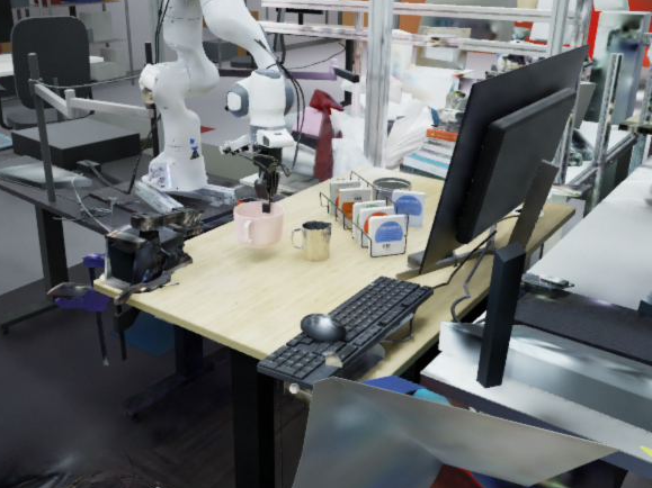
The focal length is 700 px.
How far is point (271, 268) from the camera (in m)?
1.72
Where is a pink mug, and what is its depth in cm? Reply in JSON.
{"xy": [265, 233], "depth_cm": 171.0}
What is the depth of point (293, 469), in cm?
214.8
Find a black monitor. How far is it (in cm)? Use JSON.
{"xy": [498, 142], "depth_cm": 144.1}
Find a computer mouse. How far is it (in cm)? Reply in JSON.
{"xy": [318, 328], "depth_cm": 125.8}
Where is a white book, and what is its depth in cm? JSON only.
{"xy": [380, 227], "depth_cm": 175.3}
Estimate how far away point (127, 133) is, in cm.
277.1
